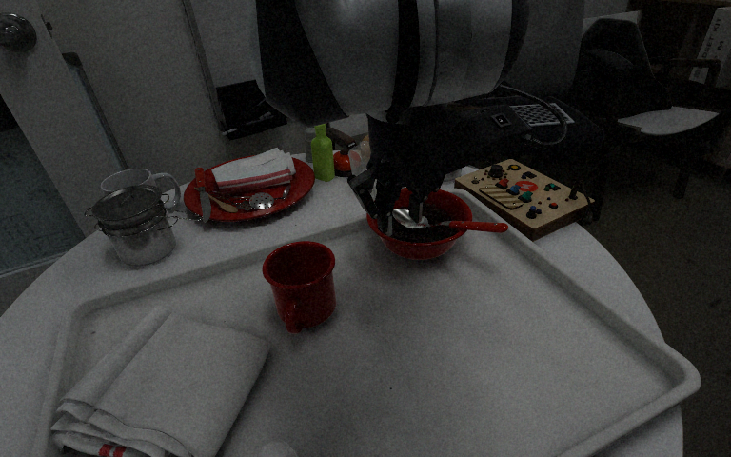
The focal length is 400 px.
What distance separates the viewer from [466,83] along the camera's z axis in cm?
25.8

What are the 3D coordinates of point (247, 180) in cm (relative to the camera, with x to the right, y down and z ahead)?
(-23.4, -9.6, 79.6)

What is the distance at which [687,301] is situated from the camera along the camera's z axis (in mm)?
1476

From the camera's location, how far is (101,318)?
21.87 inches

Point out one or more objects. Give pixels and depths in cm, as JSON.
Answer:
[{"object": "red cup", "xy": [298, 287], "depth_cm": 46.9}, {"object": "folded napkin", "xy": [238, 173], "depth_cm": 80.5}, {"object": "red bowl", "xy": [443, 245], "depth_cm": 57.8}, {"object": "spoon", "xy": [485, 227], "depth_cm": 55.3}, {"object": "white folded towel", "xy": [135, 410], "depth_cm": 41.4}]

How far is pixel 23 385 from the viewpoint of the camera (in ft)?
1.584

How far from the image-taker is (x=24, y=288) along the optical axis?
52.27 inches

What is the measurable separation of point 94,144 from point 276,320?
105.4cm

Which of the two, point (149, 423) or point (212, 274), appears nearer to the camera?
point (149, 423)

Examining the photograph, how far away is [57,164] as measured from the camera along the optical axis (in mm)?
1199

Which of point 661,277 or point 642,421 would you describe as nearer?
point 642,421

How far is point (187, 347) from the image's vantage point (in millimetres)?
474

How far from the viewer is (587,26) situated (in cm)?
193.5

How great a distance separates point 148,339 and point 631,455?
0.531 m

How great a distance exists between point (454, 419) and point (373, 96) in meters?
0.338

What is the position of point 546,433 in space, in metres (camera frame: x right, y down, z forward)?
(0.182, 0.205, 0.401)

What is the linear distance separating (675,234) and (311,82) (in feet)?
6.892

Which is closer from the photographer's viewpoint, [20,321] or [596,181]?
[20,321]
